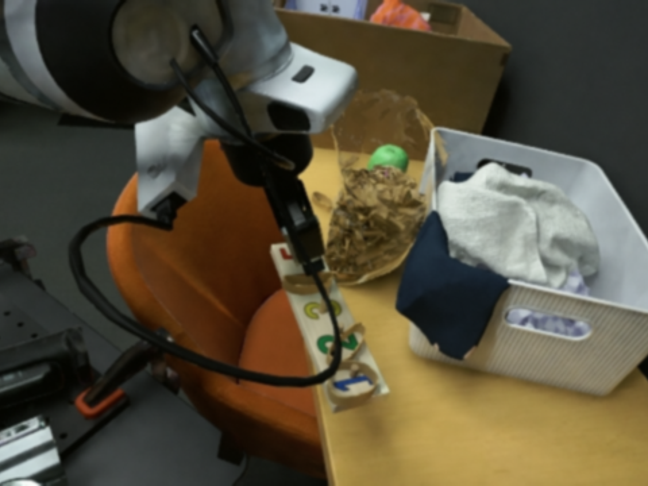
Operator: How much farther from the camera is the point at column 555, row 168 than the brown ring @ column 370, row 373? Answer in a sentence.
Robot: Along the viewing axis, the point at column 555, row 168 lies beyond the brown ring @ column 370, row 373 by 38.0 centimetres.
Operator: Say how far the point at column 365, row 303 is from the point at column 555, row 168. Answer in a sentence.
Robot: The distance separating the point at column 365, row 303 and the point at column 555, row 168 is roughly 42.3 centimetres.
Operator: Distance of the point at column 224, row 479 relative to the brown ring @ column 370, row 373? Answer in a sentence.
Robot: A string stretched from the brown ring @ column 370, row 373 to the point at column 224, row 479 would measure 17.8 centimetres.
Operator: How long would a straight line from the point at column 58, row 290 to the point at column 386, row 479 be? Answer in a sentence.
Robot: Between the point at column 58, row 290 and the point at column 386, row 479, the distance is 144.9 centimetres.
